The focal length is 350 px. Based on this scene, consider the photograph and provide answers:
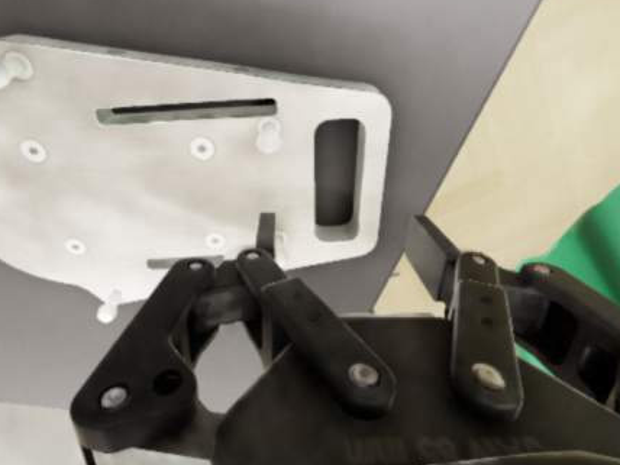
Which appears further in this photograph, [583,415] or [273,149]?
[273,149]

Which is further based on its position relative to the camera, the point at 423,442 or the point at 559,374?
the point at 559,374

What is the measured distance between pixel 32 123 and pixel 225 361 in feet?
0.864

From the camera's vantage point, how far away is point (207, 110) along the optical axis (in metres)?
0.202

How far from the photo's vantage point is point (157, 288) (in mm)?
99

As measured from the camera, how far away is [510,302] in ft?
0.405

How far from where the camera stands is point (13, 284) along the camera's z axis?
10.85 inches

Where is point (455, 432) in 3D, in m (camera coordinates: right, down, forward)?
(0.027, 0.037, 0.071)

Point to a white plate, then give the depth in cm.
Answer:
[29,136], 18.6 cm

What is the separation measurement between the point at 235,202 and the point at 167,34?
0.338 ft

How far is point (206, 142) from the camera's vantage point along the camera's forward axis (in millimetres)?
198

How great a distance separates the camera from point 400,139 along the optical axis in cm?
23.3

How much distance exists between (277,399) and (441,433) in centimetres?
3.2

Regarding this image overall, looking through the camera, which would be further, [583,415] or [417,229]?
[417,229]

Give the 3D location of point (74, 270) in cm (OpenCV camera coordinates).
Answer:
(-17.2, 2.7, 24.5)

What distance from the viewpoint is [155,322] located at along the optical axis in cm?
8.8

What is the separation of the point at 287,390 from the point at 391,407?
2.1cm

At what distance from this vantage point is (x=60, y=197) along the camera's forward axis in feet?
0.690
